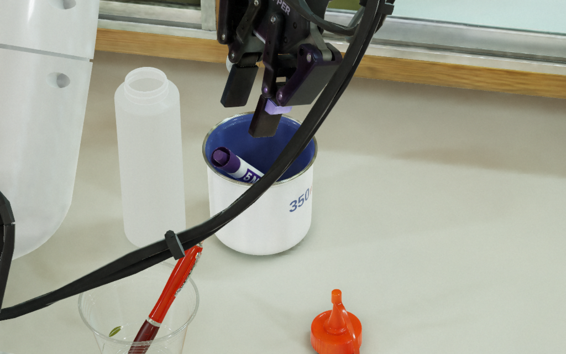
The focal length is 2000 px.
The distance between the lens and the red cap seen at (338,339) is 1.61 metres.
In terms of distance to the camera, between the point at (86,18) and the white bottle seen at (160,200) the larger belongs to the white bottle seen at (160,200).
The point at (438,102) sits 1.87 metres from the camera.
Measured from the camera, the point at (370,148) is 1.82 metres away.
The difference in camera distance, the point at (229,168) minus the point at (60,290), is 0.67 metres.
